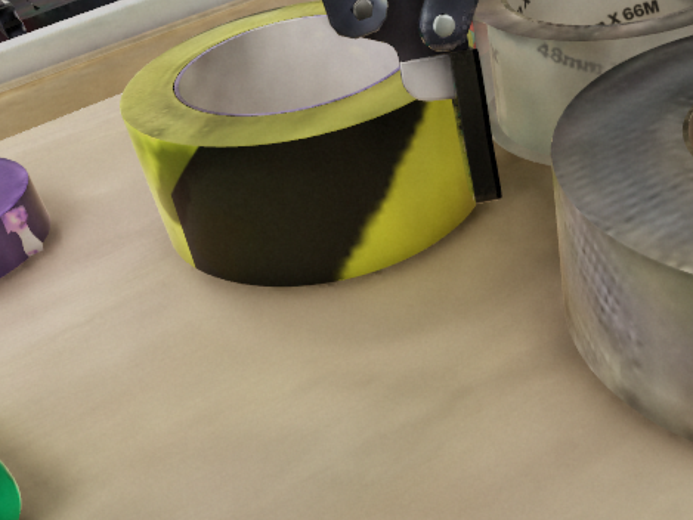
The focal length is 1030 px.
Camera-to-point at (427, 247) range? Approx. 32.0 cm
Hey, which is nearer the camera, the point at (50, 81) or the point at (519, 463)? The point at (519, 463)
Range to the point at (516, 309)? Approx. 28.8 cm
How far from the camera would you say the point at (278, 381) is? Approx. 28.1 cm
